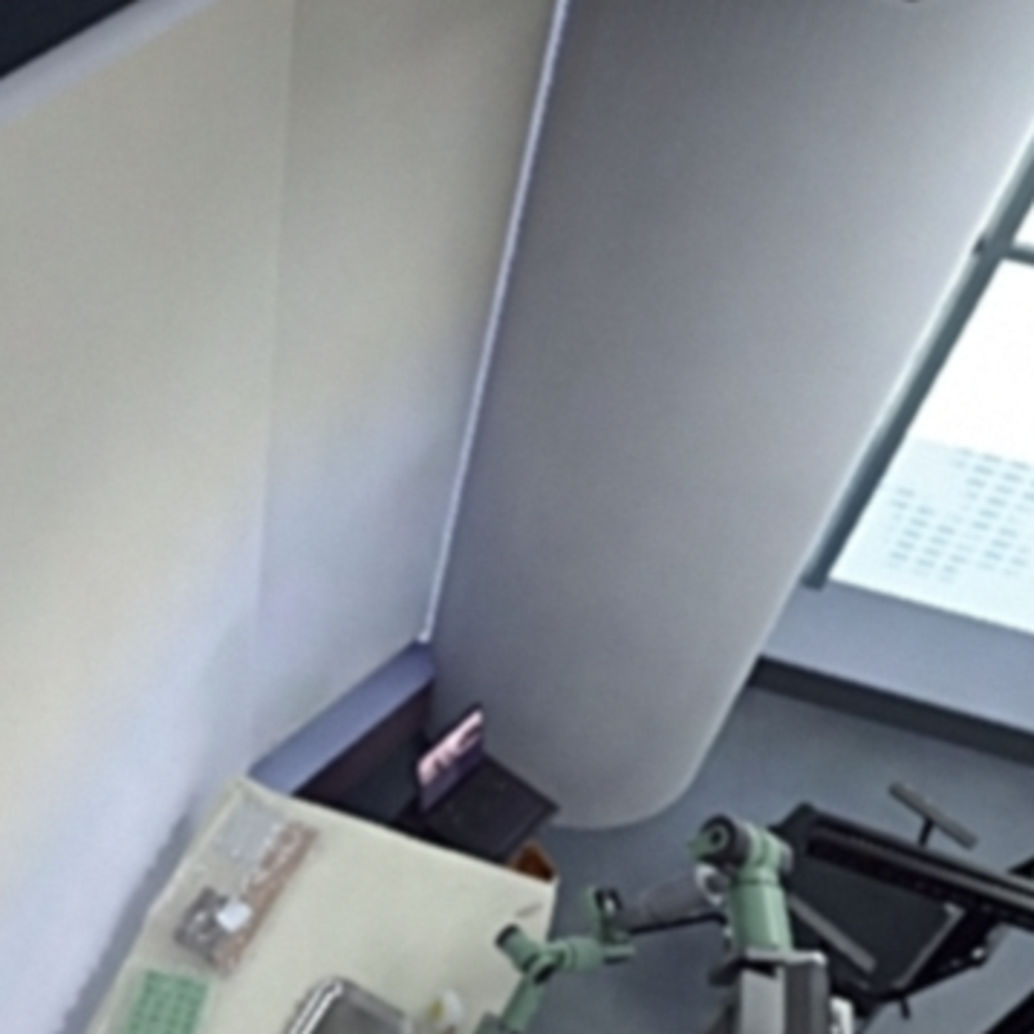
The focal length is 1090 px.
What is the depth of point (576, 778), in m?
3.273
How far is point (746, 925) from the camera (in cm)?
180.2
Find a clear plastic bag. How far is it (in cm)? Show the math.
Position in the image: (246, 867)
Edge pixels: (182, 960), (282, 803)
Size in pixels = √((282 − 182)² + (960 − 803)²) = 186 px
Actual size ≈ 40.8 cm
Depth = focal length × actual size ÷ size in pixels = 1090 × 40.8 ÷ 186 = 239.1 cm
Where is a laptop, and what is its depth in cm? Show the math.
Position in the image: (478, 798)
Edge pixels: (430, 742), (512, 837)
Size in pixels = √((512 − 430)² + (837 − 742)²) = 125 px
Actual size ≈ 33.1 cm
Depth = focal length × actual size ÷ size in pixels = 1090 × 33.1 ÷ 125 = 288.6 cm
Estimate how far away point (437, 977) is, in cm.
222.1
